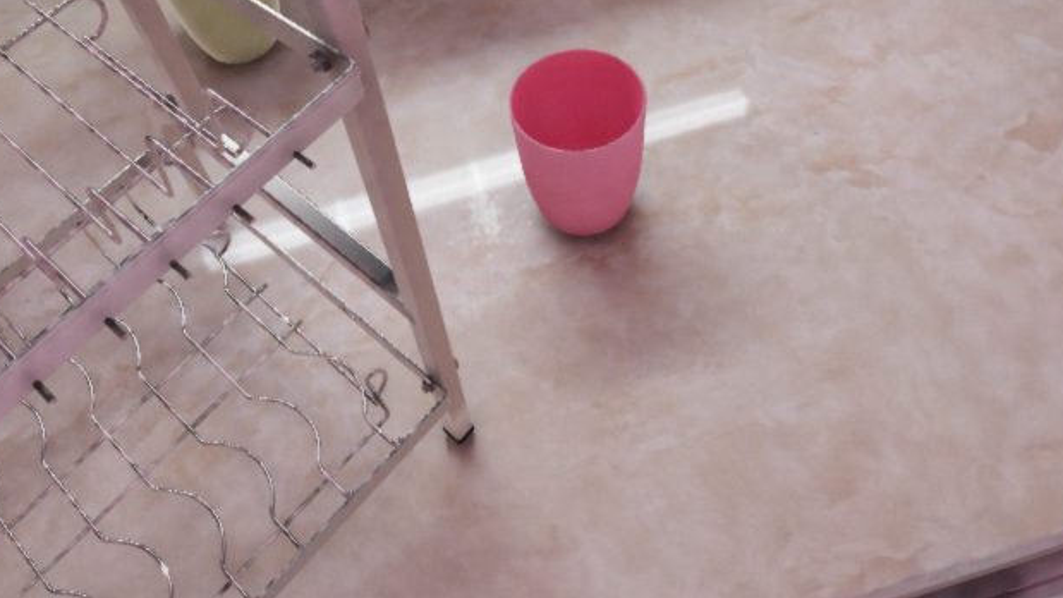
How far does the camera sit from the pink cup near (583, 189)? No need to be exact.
0.60 m.
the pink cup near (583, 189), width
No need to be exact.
0.07 m.
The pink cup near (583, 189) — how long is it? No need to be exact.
0.12 m.
